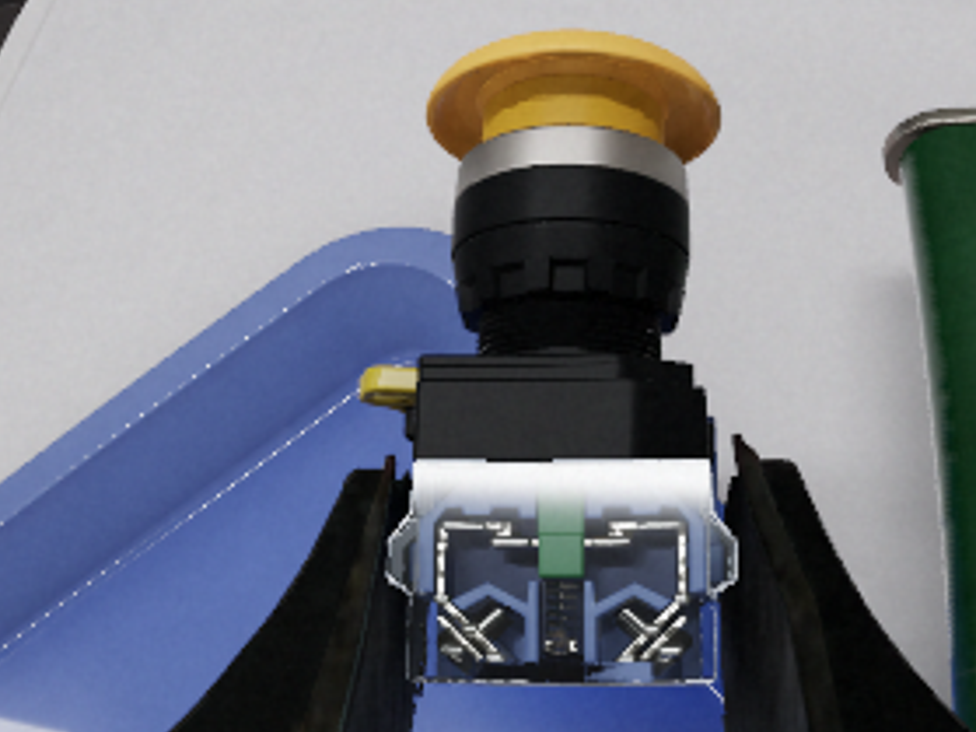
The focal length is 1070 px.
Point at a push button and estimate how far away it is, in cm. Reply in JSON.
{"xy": [575, 544], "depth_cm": 10.4}
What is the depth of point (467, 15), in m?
0.365
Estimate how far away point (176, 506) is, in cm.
26.4
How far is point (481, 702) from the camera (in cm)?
22.8
